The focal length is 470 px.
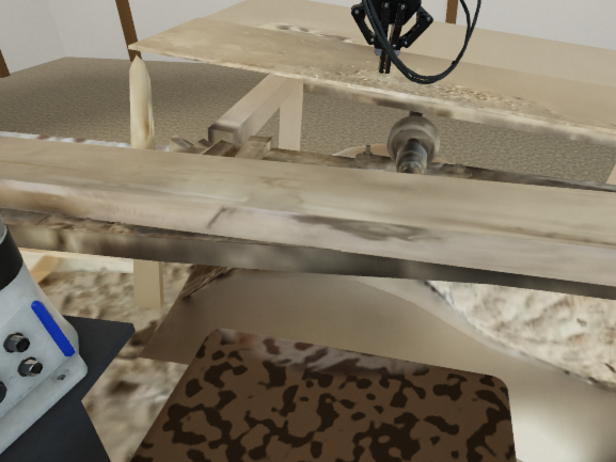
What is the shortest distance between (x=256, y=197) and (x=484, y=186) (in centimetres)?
32.7

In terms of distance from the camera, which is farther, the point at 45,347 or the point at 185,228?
the point at 185,228

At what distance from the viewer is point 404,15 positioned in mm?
723

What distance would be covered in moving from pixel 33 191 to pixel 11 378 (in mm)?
408

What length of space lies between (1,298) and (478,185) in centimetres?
58.1

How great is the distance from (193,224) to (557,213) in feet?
1.64

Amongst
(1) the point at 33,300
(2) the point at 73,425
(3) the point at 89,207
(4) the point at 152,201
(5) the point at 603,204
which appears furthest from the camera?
(3) the point at 89,207

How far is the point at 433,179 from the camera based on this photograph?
695mm

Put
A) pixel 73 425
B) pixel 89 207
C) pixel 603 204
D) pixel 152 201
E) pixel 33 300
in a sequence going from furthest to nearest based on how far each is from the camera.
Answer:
1. pixel 89 207
2. pixel 152 201
3. pixel 603 204
4. pixel 73 425
5. pixel 33 300

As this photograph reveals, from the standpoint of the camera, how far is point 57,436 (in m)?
0.49

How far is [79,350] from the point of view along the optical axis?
500 mm

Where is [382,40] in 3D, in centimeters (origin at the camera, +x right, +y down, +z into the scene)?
(9.1, -22.9, 57.2)

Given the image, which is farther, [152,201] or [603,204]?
[152,201]

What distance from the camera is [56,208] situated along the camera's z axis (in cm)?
76.0

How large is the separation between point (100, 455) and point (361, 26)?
0.69 meters

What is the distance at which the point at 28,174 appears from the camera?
0.77 metres

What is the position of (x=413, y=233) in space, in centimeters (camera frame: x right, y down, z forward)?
(13.5, 0.3, 58.8)

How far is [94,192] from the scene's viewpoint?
71.8 cm

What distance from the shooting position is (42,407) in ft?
1.42

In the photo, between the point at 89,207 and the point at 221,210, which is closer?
the point at 221,210

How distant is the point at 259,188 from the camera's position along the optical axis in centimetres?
69.6

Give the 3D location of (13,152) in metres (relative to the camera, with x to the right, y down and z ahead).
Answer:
(-0.500, -0.134, 0.859)

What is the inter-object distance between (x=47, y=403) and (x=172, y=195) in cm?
32.7
